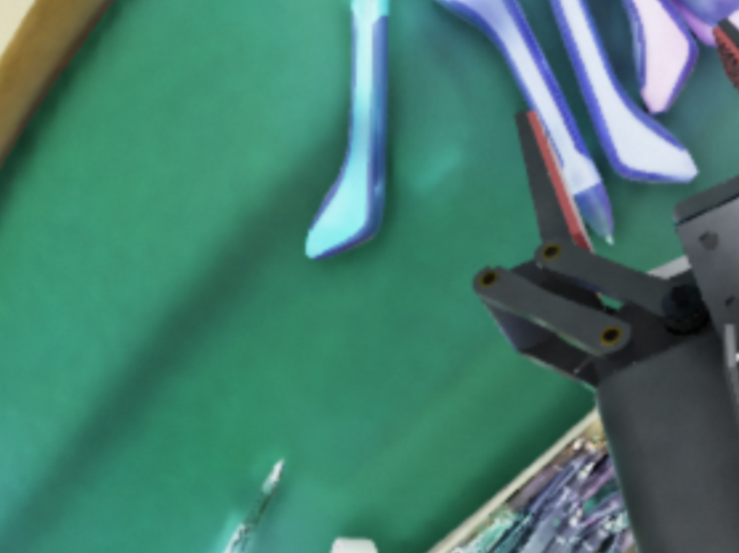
- Which is more close to camera, pixel (570,6) or pixel (665,386)? Answer in a sentence.
- In the depth comparison of pixel (570,6) and pixel (665,386), the closer one is pixel (665,386).
- Camera distance of pixel (708,214) in cm? Round it. Answer in a sentence.
- The range from the camera to pixel (708,214) is 16 centimeters.
- Tell me which of pixel (540,264) and pixel (275,471) sits nearer to the lens. Answer in a sentence.
- Depth-wise, of pixel (540,264) and pixel (275,471), the nearer is pixel (540,264).
- What's the distance to pixel (687,14) from the camera position in cm? Round it. Answer in a sentence.
- In camera coordinates, pixel (687,14) has a depth of 37 centimeters.
- Could you work out the distance between pixel (540,264) and pixel (570,6) in cm? Round it. Answer in a sentence.
- Taking depth into account, pixel (540,264) and pixel (570,6) are 22 centimeters apart.
- Give the 3D distance separating pixel (665,386) and pixel (687,14). I need it in cm. Round it. Answer in a sentence.
- Pixel (665,386) and pixel (687,14) sit about 26 centimeters from each other.
- In the actual world, pixel (708,214) is how far from pixel (275,471) in cm? Round it. Answer in a sentence.
- From pixel (708,214) to pixel (275,471) it is 37 centimeters.
